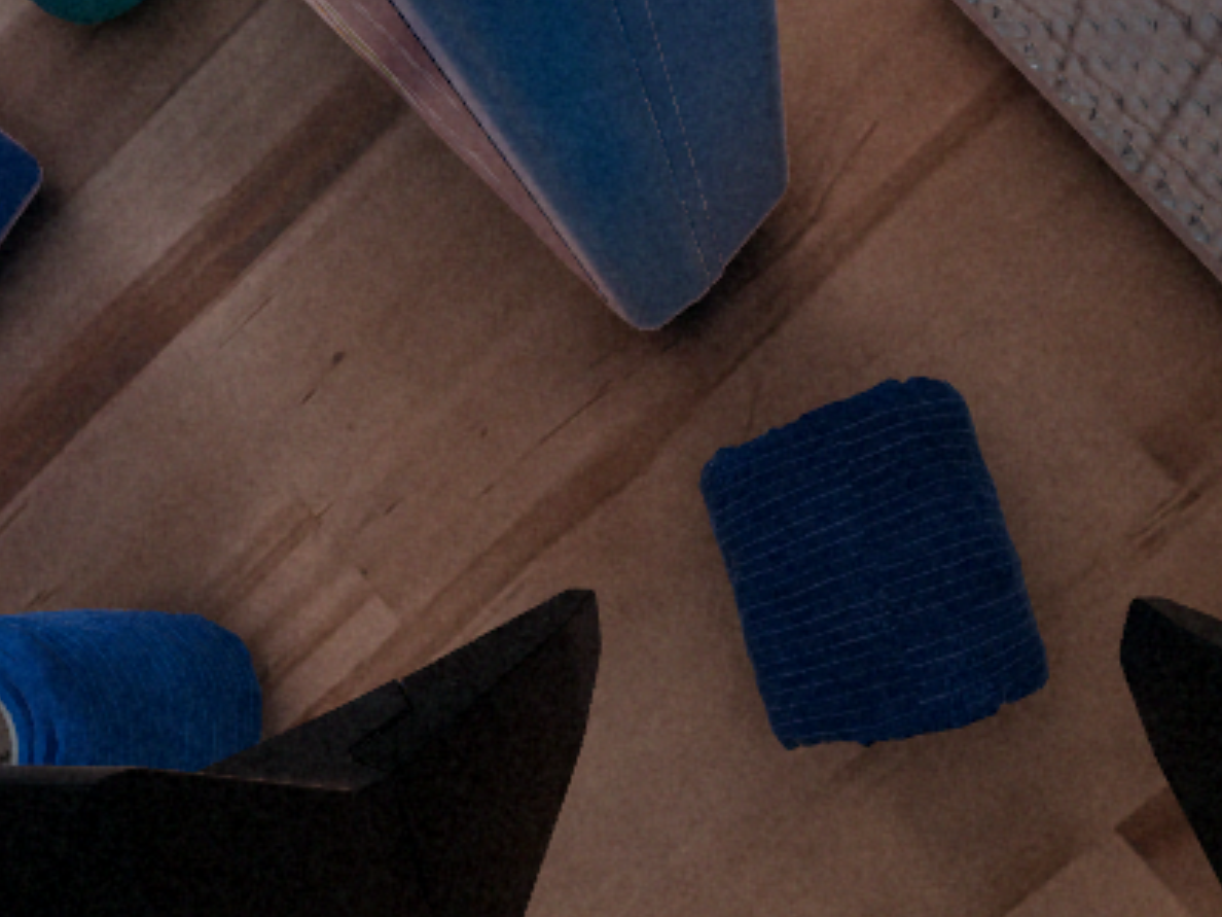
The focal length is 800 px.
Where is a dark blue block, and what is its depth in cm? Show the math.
Position in the image: (868, 554)
Edge pixels: (823, 407), (921, 734)
Apparent size = √((921 − 823)² + (734 − 407)²) = 341 px
True size ≈ 5.1 cm
Depth = focal length × true size / apparent size = 800 × 5.1 / 341 = 12.0 cm
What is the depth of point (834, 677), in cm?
12.3
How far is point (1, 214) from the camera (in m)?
0.184
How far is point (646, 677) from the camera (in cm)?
17.3
